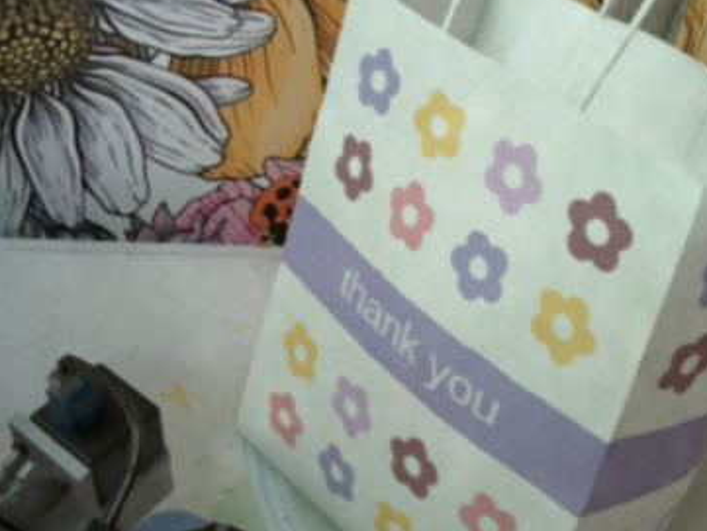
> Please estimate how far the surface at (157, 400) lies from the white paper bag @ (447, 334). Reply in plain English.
The 3D distance between the surface at (157, 400) and the white paper bag @ (447, 334) comes to 22.4cm.
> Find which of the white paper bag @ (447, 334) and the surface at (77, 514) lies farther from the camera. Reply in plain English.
Ranking the white paper bag @ (447, 334) and the surface at (77, 514) by depth, the farther comes out as the white paper bag @ (447, 334).
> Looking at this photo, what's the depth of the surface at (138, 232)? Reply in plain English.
In camera coordinates, the surface at (138, 232) has a depth of 81.4cm.
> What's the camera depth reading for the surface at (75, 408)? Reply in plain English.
The camera is separated from the surface at (75, 408) by 32.6cm.
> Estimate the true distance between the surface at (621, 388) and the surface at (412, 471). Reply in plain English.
In the real scene, the surface at (621, 388) and the surface at (412, 471) are separated by 12.6cm, point to point.
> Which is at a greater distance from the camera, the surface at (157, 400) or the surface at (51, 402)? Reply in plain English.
In terms of distance to the camera, between the surface at (157, 400) and the surface at (51, 402) the larger belongs to the surface at (157, 400).
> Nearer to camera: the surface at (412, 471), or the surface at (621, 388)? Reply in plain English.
Depth-wise, of the surface at (412, 471) and the surface at (621, 388), the nearer is the surface at (621, 388).
